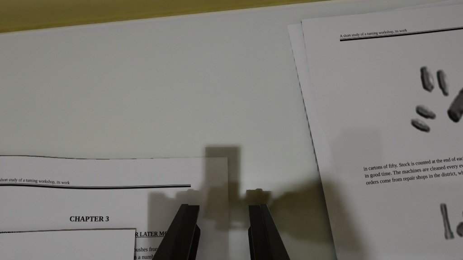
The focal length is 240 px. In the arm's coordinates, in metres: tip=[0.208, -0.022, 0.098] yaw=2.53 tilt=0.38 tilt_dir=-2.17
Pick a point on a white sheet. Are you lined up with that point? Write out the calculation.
White sheet: at (326, 172)
Spot straight below the gripper: (225, 212)
Gap right in the image: about 0.079 m
Gap up in the image: about 0.031 m
Image right, in the arm's axes = (cos(yaw), sin(yaw)) = (cos(2.53), sin(2.53)) = (-0.819, 0.574)
Image up, in the arm's axes = (-sin(yaw), cos(yaw)) = (-0.574, -0.819)
Move = gap right * image right + gap up * image up = 0.079 * (-0.819, 0.574) + 0.031 * (-0.574, -0.819) = (-0.082, 0.020) m
Target = tip + move = (0.208, -0.022) + (-0.082, 0.020) = (0.126, -0.002) m
Length of the move = sqrt((-0.082)^2 + 0.020^2) = 0.084 m
Lined up (within 0.02 m)? 0.084 >= 0.02, so no
